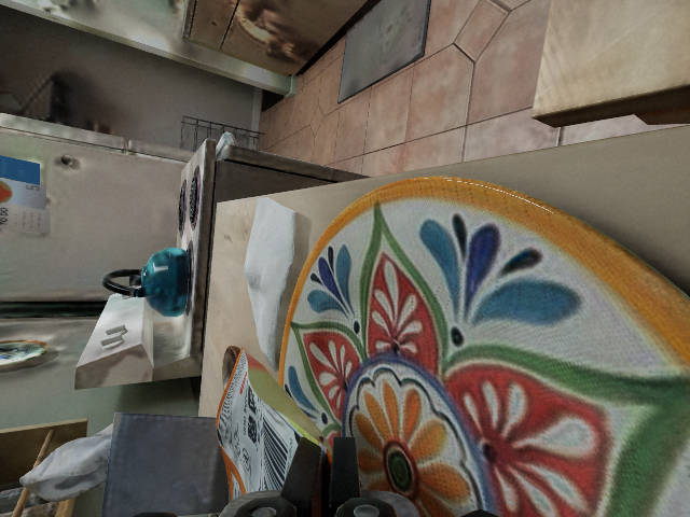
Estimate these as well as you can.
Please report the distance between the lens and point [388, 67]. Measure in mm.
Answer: The distance from the camera to point [388, 67] is 1742 mm.
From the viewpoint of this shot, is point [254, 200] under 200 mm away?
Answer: no
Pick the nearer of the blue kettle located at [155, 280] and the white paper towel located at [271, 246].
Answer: Of the blue kettle located at [155, 280] and the white paper towel located at [271, 246], the camera is closer to the white paper towel.
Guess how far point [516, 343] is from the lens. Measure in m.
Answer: The range from the camera to point [516, 343] is 0.105 m.
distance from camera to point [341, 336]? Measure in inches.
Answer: From the lens, point [341, 336] is about 8.2 in away.
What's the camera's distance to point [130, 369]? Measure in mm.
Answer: The estimated depth of point [130, 369] from the camera is 817 mm.
